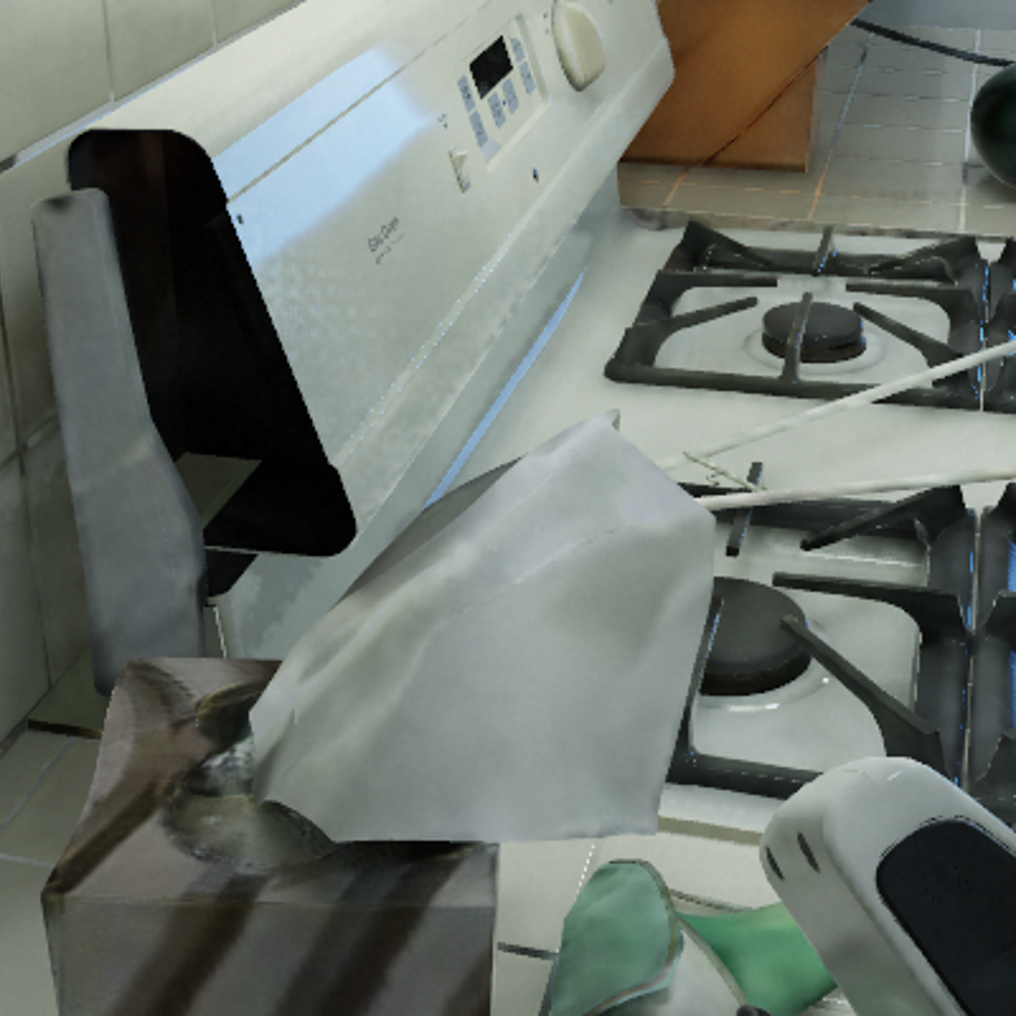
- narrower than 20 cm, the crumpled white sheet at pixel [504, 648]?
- yes
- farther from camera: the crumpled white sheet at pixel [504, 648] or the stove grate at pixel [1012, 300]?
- the stove grate
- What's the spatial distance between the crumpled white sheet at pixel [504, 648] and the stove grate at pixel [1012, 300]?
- 76.6 cm
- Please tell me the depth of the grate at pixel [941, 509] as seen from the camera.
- 87.2 cm
